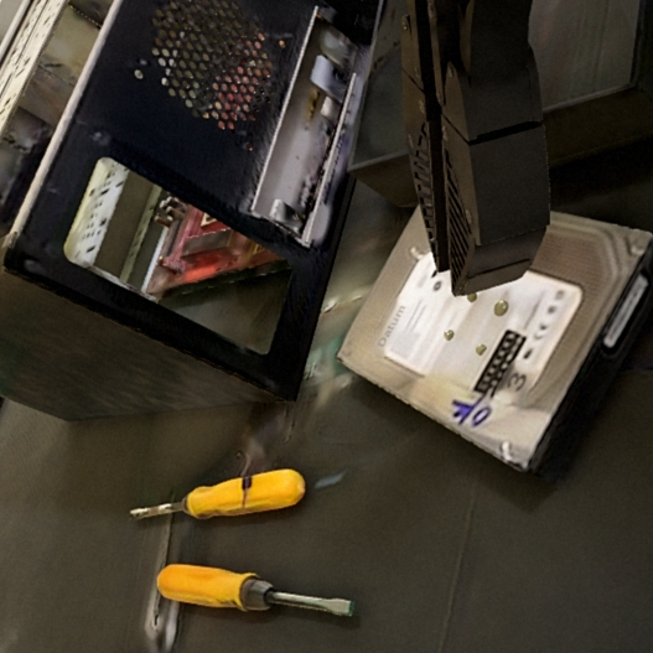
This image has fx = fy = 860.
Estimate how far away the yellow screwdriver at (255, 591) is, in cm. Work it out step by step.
True span ≈ 1.7 cm
Edge pixels: (253, 610), (258, 576)
Span in the image = sqrt((258 - 253)^2 + (610 - 576)^2) = 34 px
Distance = focal length * true span / span in the image = 860 * 1.7 / 34 = 43.0 cm
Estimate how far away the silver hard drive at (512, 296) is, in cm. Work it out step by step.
True span ≈ 9.9 cm
Edge pixels: (442, 424), (559, 212)
Span in the image = sqrt((559 - 442)^2 + (424 - 212)^2) = 242 px
Distance = focal length * true span / span in the image = 860 * 9.9 / 242 = 35.2 cm
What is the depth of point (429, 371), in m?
0.369
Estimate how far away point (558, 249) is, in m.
0.341
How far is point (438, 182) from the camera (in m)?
0.310
